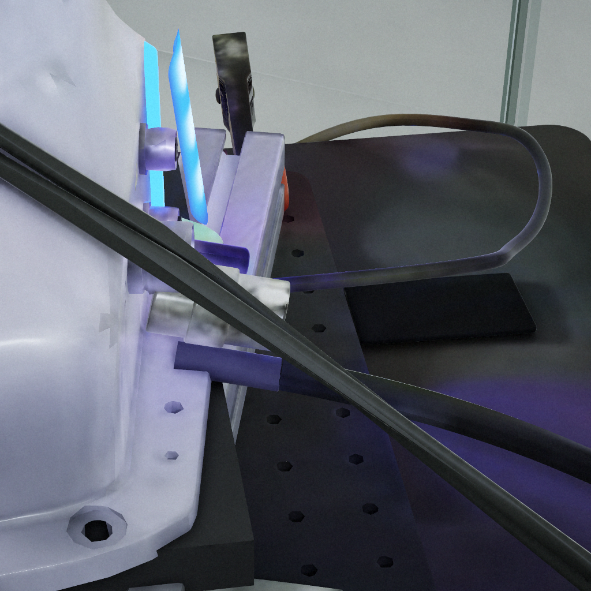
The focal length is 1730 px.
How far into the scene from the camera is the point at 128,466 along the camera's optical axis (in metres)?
0.51

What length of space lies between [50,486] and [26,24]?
0.13m

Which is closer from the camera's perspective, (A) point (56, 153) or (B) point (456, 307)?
(A) point (56, 153)

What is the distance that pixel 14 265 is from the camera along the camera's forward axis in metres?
0.47

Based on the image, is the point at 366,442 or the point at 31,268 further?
the point at 366,442

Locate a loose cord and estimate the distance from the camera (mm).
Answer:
[458, 421], 552 mm

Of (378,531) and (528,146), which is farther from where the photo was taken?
(528,146)

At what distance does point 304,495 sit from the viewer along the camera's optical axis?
594 millimetres

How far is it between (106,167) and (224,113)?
0.28 m

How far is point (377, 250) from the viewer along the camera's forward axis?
735mm

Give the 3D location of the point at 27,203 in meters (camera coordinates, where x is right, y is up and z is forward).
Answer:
(-0.074, 0.026, 0.481)

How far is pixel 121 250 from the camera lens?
1.535ft

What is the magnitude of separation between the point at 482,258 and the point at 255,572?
13.8 cm

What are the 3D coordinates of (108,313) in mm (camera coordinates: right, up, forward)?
(-52, -5, 481)

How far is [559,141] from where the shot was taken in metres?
0.81

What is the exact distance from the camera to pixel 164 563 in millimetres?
493

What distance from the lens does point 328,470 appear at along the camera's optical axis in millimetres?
605

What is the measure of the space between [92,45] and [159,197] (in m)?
0.10
